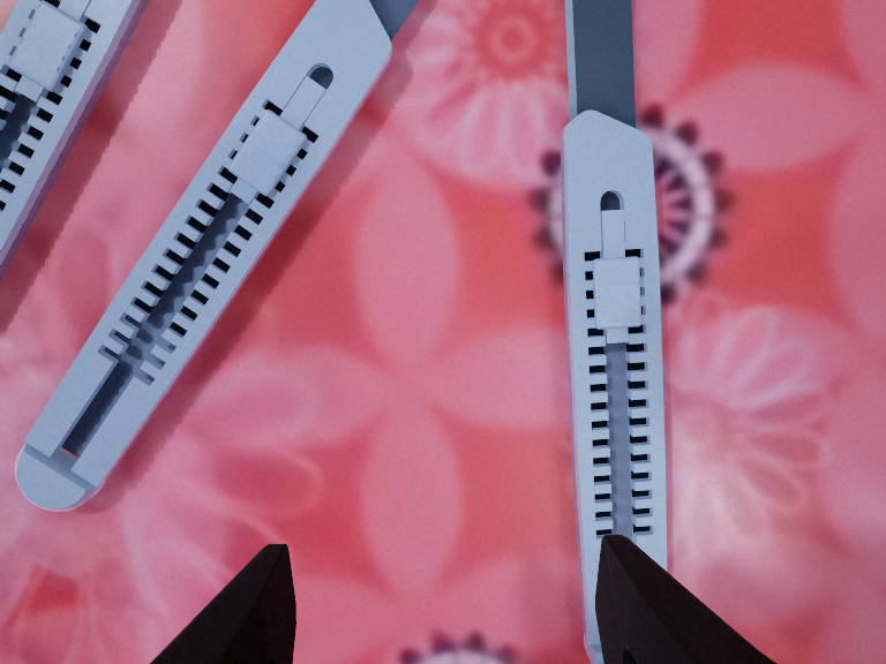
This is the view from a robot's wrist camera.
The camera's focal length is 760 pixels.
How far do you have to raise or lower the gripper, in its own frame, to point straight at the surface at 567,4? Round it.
up 7 cm
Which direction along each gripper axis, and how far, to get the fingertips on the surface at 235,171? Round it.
left 5 cm, up 3 cm, forward 10 cm
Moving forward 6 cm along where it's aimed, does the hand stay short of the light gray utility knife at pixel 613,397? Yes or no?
yes
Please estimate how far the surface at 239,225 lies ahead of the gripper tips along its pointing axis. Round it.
10 cm
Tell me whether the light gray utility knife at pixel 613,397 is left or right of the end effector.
right
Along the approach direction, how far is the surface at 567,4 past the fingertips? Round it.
13 cm
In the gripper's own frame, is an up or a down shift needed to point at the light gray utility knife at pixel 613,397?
down
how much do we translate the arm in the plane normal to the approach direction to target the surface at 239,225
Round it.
left 5 cm, up 2 cm
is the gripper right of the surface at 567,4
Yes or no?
no
